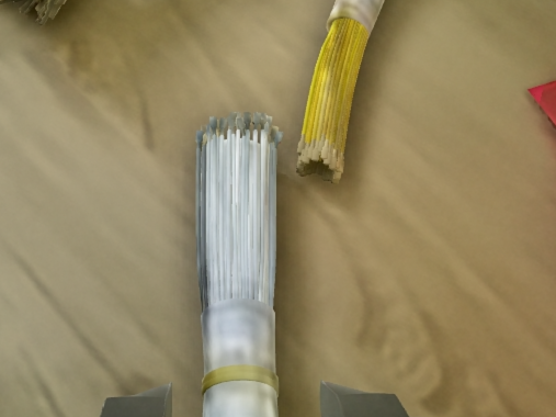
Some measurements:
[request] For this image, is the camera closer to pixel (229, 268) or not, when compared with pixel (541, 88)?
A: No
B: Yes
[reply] B
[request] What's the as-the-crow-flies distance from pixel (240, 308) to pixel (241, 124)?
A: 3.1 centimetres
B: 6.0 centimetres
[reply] B
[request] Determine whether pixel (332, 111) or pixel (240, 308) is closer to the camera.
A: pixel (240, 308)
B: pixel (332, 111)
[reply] A
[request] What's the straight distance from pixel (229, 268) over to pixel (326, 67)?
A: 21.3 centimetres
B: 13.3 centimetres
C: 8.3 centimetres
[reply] C
